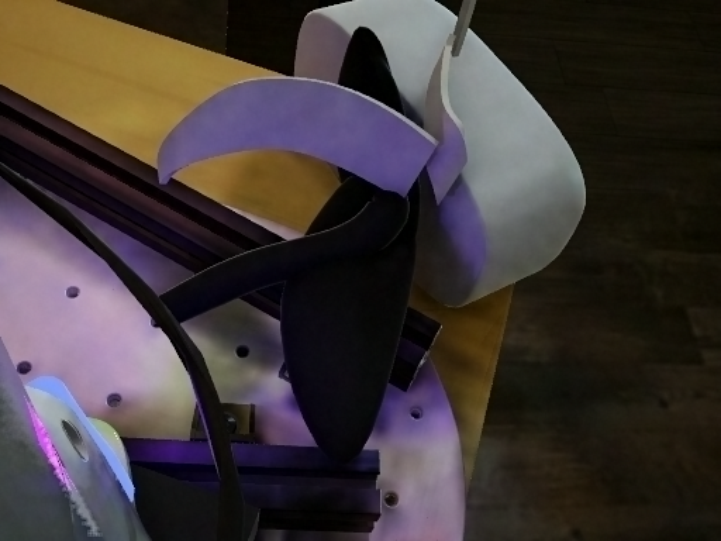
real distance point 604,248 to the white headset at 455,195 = 1.584 meters.
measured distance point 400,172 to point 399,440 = 0.113 meters.
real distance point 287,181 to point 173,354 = 0.121 meters.
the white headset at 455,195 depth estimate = 0.328 meters.
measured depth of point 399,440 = 0.332 meters.
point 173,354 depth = 0.338 meters.
